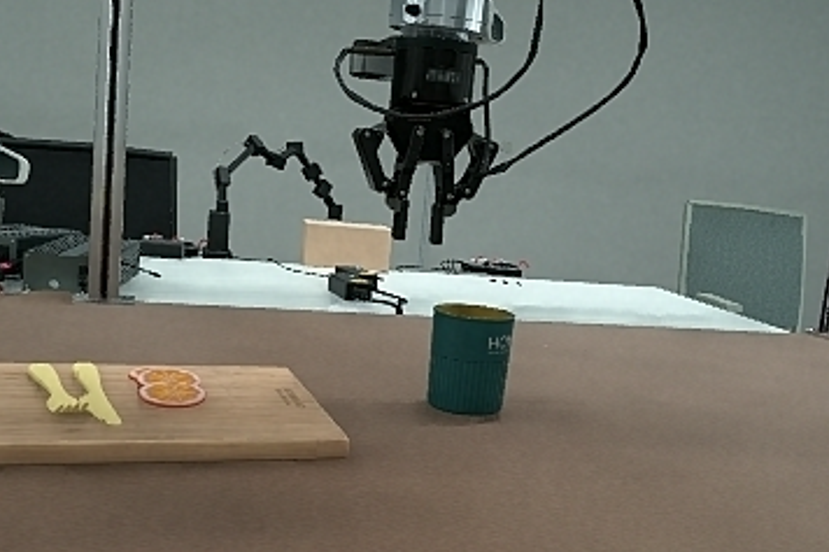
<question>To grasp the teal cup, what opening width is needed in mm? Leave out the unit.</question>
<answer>75</answer>
